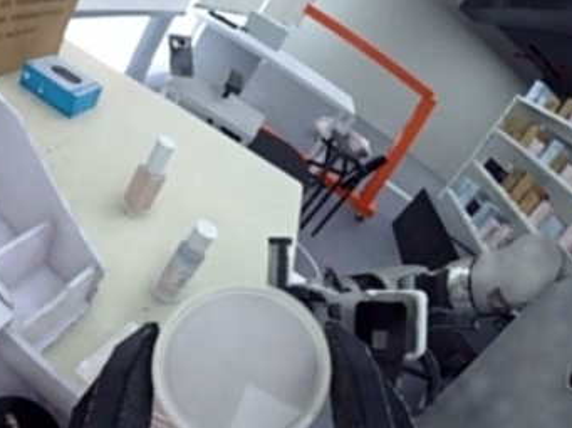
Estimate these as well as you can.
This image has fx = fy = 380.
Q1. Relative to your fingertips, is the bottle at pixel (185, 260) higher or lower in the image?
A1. Higher.

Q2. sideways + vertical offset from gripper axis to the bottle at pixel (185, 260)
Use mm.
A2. Left: 56 millimeters, down: 138 millimeters.

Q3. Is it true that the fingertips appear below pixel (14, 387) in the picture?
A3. No.

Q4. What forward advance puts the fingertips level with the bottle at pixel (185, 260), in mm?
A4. 197 millimeters.

